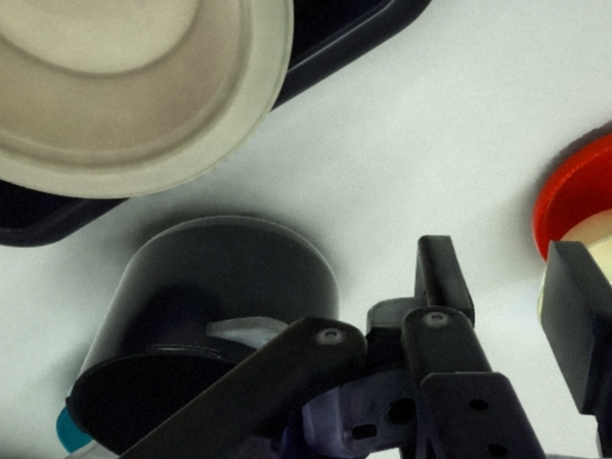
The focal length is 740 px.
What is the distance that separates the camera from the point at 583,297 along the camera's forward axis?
0.450 ft

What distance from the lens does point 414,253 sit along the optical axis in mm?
354

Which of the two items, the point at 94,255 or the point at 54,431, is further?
the point at 54,431

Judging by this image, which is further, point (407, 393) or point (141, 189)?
point (141, 189)

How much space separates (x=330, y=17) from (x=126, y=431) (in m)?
0.219

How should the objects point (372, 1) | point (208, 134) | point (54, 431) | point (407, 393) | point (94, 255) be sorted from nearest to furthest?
1. point (407, 393)
2. point (372, 1)
3. point (208, 134)
4. point (94, 255)
5. point (54, 431)

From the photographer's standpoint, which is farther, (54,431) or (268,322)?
(54,431)

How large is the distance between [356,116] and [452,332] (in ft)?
0.634

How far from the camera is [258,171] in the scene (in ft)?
1.066

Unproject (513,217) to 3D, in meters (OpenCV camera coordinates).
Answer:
(0.095, -0.006, 0.334)

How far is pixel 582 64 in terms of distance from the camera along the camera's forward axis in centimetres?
27.8

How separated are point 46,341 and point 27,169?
6.77 inches

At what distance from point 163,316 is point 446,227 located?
5.36 inches

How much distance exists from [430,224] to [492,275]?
0.157ft

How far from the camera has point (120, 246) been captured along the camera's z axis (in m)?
0.364

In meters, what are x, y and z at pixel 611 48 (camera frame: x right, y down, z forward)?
(0.114, -0.068, 0.273)

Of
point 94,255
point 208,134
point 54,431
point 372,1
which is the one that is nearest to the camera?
point 372,1

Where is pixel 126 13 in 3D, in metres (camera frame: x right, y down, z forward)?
(-0.066, -0.079, 0.273)

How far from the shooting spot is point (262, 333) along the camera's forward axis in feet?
0.896

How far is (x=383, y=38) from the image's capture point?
0.245 meters

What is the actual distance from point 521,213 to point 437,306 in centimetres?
21.9

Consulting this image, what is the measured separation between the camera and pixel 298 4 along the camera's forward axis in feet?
0.877

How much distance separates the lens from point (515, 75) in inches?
11.16
